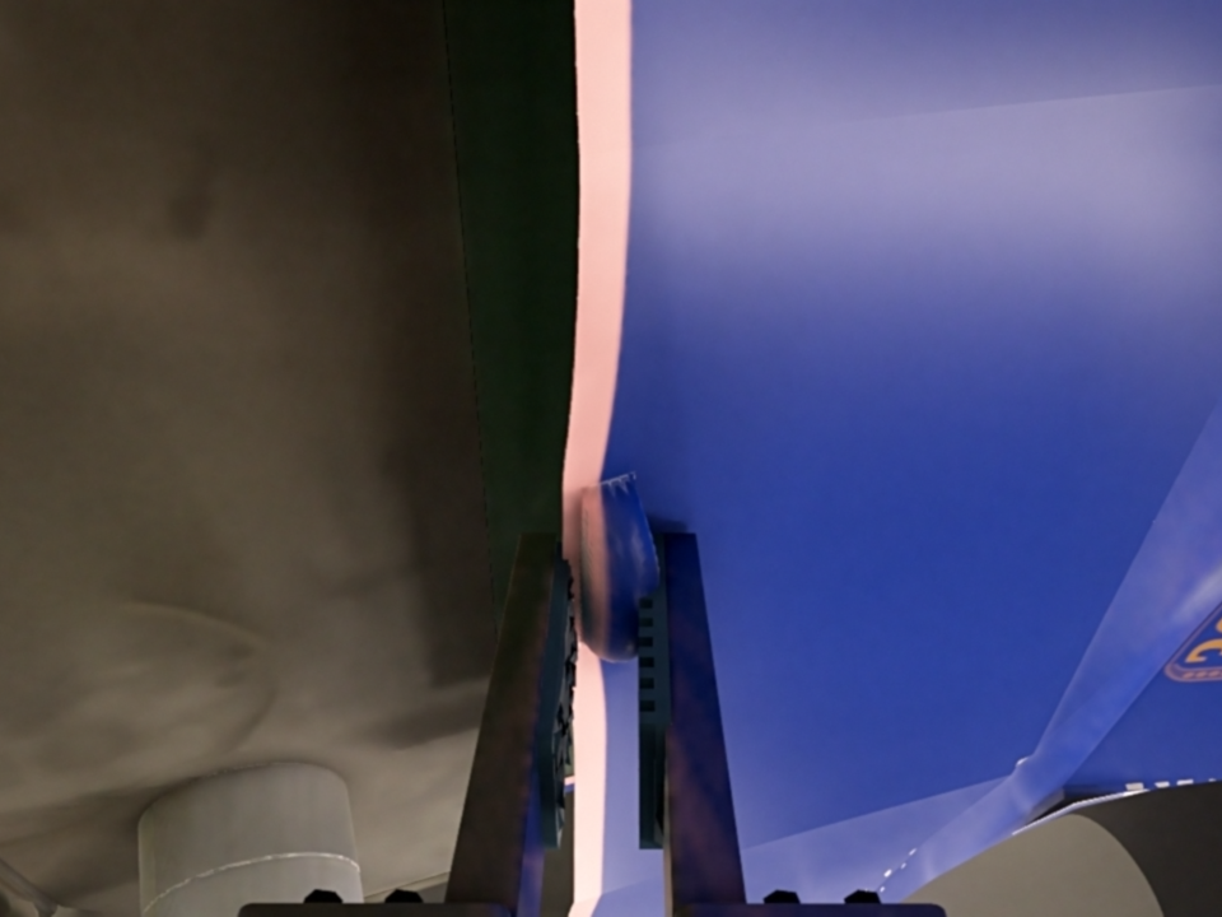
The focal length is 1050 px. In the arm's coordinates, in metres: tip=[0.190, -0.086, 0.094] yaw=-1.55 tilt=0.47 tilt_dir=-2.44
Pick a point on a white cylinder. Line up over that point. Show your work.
White cylinder: pixel (284, 803)
Where the gripper would land: (420, 53)
Gap right in the picture ≈ -0.131 m
Gap up in the picture ≈ -0.370 m
Picture right, in the arm's axes = (cos(yaw), sin(yaw)) = (cos(-1.55), sin(-1.55)) = (0.021, -1.000)
Picture up, in the arm's axes = (-sin(yaw), cos(yaw)) = (1.000, 0.021)
Move = gap right × picture right + gap up × picture up = -0.131 × (0.021, -1.000) + (-0.370) × (1.000, 0.021) = (-0.373, 0.123) m
New position = tip + move = (0.190, -0.086) + (-0.373, 0.123) = (-0.183, 0.037) m
Distance to move = √((-0.373)² + 0.123²) = 0.393 m
Lined up before the move (within 0.02 m)? 0.393 ≥ 0.02, so no
